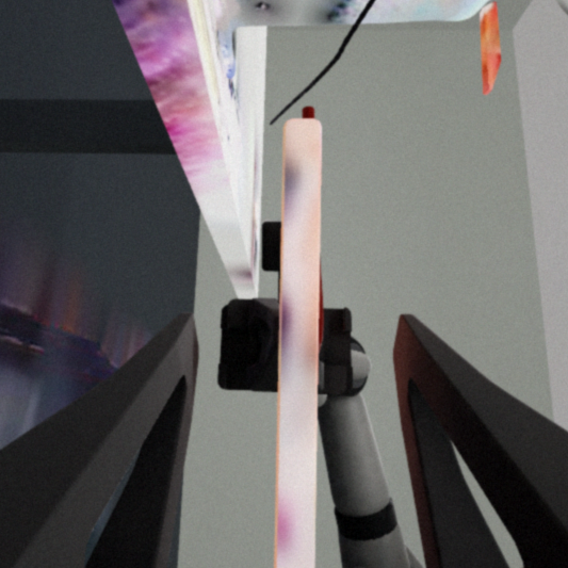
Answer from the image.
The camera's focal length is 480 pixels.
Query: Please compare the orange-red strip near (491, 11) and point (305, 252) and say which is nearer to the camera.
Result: Point (305, 252) is nearer.
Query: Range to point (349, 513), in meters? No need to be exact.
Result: I'd say 0.50 meters.
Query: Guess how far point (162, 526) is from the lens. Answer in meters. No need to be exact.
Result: 0.09 meters from the camera.
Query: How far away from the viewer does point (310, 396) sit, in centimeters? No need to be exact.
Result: The depth is 11 centimeters.
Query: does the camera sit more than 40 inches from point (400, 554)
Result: no
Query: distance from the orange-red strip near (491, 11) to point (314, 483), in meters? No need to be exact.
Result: That's roughly 0.35 meters.
